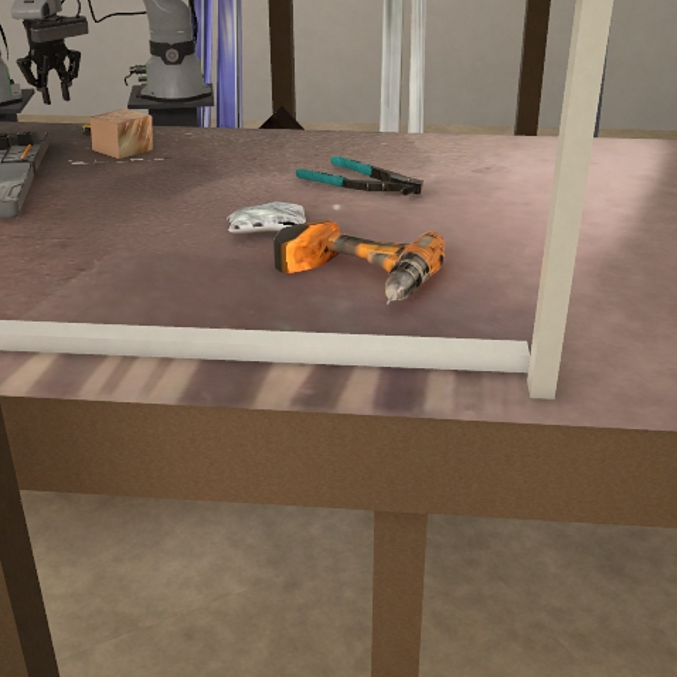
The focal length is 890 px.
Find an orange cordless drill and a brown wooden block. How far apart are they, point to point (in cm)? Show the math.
Orange cordless drill: at (394, 258), depth ≈ 133.3 cm
Brown wooden block: at (136, 132), depth ≈ 192.2 cm
Offset in the image plane ≈ 62.1 cm
Depth offset = 192.2 − 133.3 = 58.9 cm
Total distance = √(offset in the image plane² + depth offset²) = √(62.1² + 58.9²) = 85.6 cm
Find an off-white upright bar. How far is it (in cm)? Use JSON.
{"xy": [596, 12], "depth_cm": 85.4}
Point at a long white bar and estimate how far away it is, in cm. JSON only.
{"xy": [29, 332], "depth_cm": 115.9}
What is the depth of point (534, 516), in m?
1.094
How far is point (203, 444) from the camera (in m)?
1.087
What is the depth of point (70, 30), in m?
1.817
